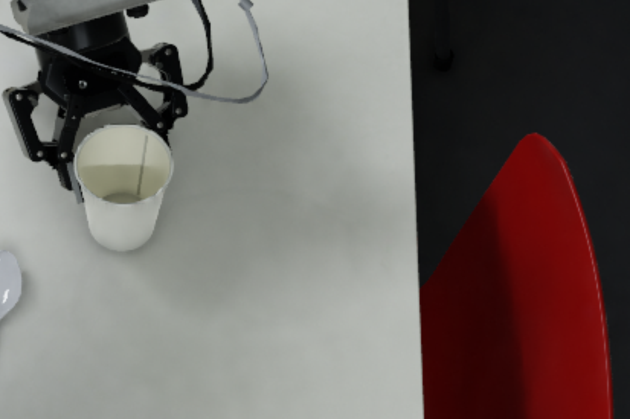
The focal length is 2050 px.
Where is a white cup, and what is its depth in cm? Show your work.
Position in the image: (118, 186)
Edge pixels: (84, 196), (172, 173)
Apparent size = √((172 - 84)² + (196 - 173)²) = 91 px
Physical size ≈ 7.1 cm
Depth = focal length · physical size / apparent size = 2050 · 7.1 / 91 = 159.9 cm
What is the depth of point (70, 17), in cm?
149.8
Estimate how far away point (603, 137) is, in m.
2.664
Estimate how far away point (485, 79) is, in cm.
270.4
